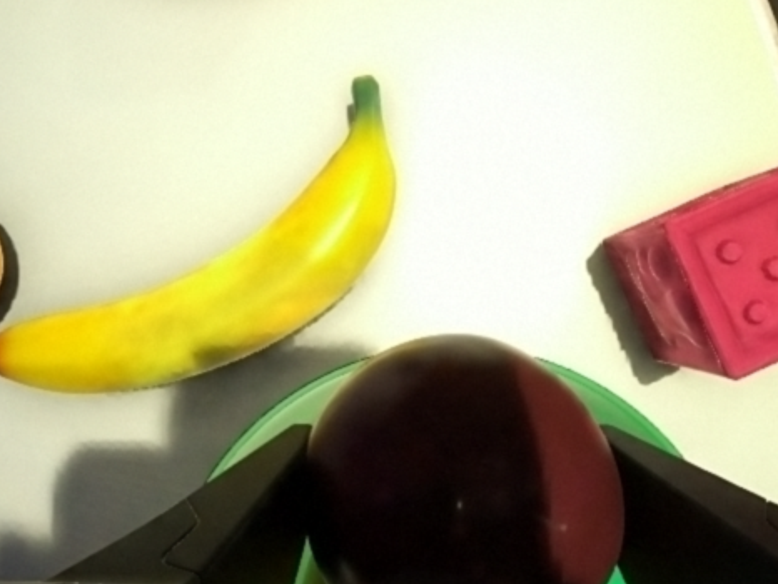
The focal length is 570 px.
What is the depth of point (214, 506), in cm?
7.5
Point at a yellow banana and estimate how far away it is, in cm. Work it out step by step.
Position in the image: (254, 302)
Endpoints: (61, 392), (392, 156)
Size in the image = sqrt((392 - 61)^2 + (392 - 156)^2) = 407 px
Actual size: about 14.9 cm
Depth = focal length * actual size / size in the image = 570 * 14.9 / 407 = 20.9 cm
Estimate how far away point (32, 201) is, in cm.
23.3
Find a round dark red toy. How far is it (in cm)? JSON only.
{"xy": [413, 488], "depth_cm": 7.6}
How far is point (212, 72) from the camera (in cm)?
23.1
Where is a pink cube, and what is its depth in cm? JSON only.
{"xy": [750, 312], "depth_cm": 17.5}
